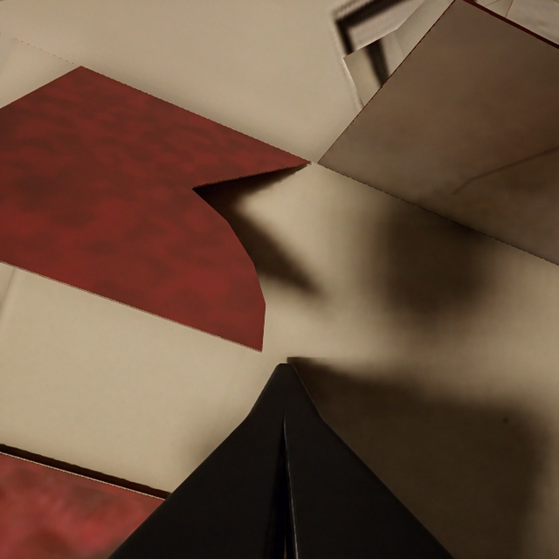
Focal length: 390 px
[request] What's the depth to the point at 412,124? Roughly is fine.
[reply] The estimated depth of the point at 412,124 from the camera is 7 cm.
[request] Which object, the point at 100,251 or the point at 59,551, has more distance to the camera?
[reply] Checking the point at 100,251 against the point at 59,551, the farther from the camera turns out to be the point at 59,551.
[request] which of the point at 459,479 and the point at 61,10 does the camera see from farther away
[reply] Between the point at 459,479 and the point at 61,10, the object deeper in the scene is the point at 459,479.
[request] What's the distance between the point at 459,479 and the point at 509,48? Roughly is fine.
[reply] distance from the point at 459,479 to the point at 509,48 is roughly 13 cm
[request] Range to the point at 87,184? Roughly is fine.
[reply] The camera is separated from the point at 87,184 by 7 cm.
[request] Let me know whether the point at 509,48 is farther from the camera than 8 cm. Yes or no?
[reply] no
